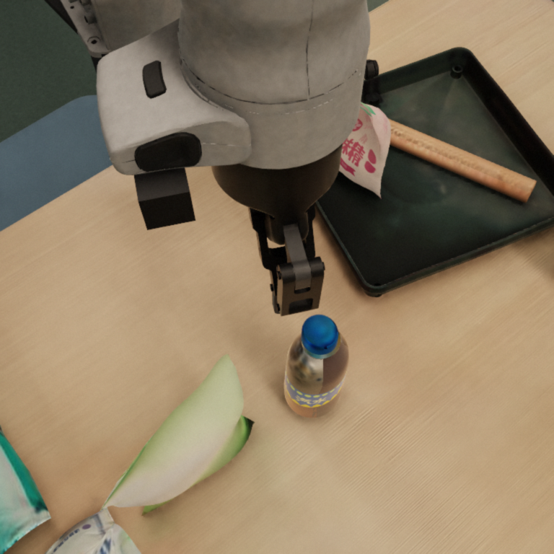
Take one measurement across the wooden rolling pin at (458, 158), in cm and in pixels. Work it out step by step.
Actual span ≈ 2.8 cm
Edges: (453, 172), (462, 150)
Apparent span = √((462 − 453)² + (172 − 150)²) = 24 px
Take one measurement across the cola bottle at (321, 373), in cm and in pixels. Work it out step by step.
Actual span ≈ 5.5 cm
Edges: (285, 369), (345, 377)
Apparent span = √((345 − 285)² + (377 − 369)²) = 61 px
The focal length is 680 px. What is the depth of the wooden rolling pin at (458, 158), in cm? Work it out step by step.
Depth = focal length × actual span ÷ apparent span = 680 × 2.8 ÷ 24 = 79.3 cm
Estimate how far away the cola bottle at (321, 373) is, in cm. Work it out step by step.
Depth = focal length × actual span ÷ apparent span = 680 × 5.5 ÷ 61 = 61.3 cm
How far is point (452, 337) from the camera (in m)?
0.726
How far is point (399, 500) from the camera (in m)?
0.646
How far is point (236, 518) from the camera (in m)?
0.639
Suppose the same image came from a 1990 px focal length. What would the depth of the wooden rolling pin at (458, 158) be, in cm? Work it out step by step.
Depth = focal length × actual span ÷ apparent span = 1990 × 2.8 ÷ 24 = 232.2 cm
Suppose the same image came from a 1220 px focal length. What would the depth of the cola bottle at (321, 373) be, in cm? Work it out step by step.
Depth = focal length × actual span ÷ apparent span = 1220 × 5.5 ÷ 61 = 110.0 cm
